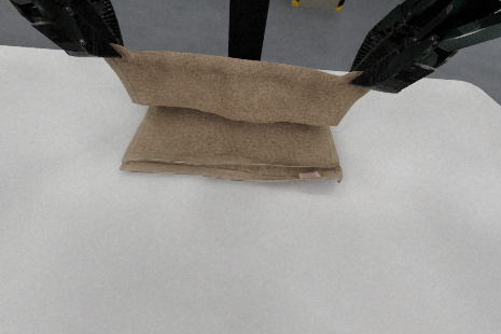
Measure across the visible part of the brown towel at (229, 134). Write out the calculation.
Actual size ~ 16.6 cm
Opposite edges: (225, 179), (238, 59)
Size in pixels = sqrt((238 - 225)**2 + (179 - 59)**2) = 121 px
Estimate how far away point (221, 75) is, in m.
0.29
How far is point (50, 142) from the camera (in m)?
0.33
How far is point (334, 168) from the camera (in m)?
0.33
